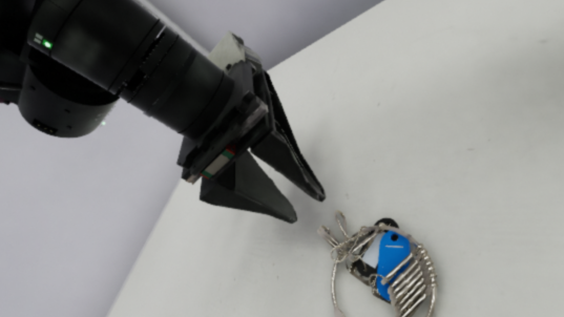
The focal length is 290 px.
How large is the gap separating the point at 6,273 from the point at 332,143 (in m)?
0.585

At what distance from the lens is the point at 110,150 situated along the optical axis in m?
0.621

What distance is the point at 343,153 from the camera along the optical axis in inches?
12.45

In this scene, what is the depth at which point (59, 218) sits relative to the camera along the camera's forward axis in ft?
1.810

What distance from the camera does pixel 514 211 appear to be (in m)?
0.174

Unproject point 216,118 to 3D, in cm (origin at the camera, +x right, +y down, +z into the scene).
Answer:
(-4.4, -2.8, 19.6)

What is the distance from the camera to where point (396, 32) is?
36.6 centimetres

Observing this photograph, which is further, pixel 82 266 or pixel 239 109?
pixel 82 266

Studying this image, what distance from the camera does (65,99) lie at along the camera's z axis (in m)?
0.189

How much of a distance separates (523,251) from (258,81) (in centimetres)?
21.3

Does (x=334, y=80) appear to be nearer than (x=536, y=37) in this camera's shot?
No

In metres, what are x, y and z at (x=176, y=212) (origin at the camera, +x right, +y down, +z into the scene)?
(-0.214, 0.110, 0.595)

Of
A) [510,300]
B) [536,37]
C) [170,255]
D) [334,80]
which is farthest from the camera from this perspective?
[170,255]

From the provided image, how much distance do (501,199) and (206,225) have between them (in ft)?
1.305

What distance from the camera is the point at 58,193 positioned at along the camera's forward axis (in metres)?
0.556

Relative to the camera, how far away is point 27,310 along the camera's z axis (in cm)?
50.9

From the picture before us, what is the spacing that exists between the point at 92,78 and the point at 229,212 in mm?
294
